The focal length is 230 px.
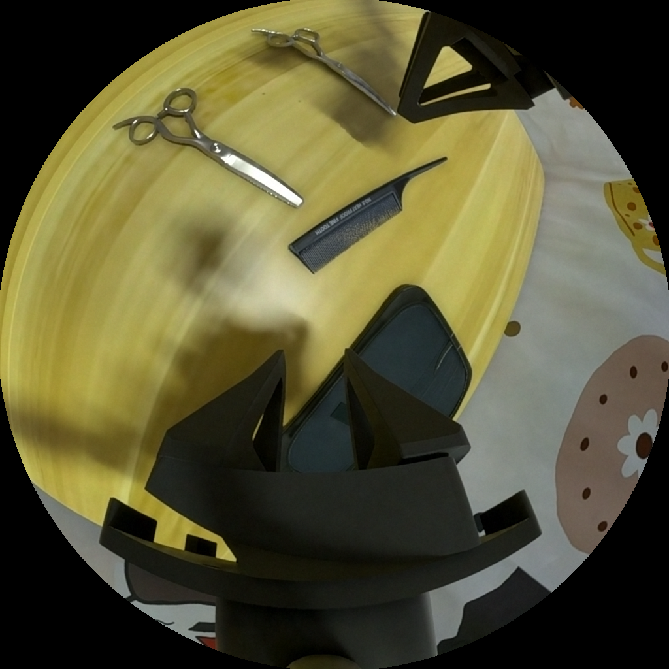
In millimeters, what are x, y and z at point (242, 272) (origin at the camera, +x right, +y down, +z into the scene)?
(-60, -40, 139)

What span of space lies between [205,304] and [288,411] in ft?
0.34

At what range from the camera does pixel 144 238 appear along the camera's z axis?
0.10m

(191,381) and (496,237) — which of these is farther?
(496,237)

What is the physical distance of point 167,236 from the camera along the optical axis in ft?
0.37

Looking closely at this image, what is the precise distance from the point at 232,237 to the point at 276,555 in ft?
0.51

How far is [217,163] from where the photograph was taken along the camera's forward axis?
11.1cm

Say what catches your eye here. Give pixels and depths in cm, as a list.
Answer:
- black tail comb (354,211): 15.3 cm
- silver scissors (358,81): 11.8 cm

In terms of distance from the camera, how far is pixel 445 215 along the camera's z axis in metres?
0.19

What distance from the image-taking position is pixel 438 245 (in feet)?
0.65

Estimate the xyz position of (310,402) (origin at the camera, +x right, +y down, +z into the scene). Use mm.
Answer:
(-19, 53, 177)

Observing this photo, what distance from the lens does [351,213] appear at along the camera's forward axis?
15.3 cm

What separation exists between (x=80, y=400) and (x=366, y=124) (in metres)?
0.33

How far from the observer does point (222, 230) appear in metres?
0.13

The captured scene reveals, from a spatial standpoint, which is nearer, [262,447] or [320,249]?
[262,447]

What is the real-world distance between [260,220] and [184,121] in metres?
0.10

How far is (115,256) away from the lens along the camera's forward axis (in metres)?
0.10

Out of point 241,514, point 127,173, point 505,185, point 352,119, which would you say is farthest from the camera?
point 505,185
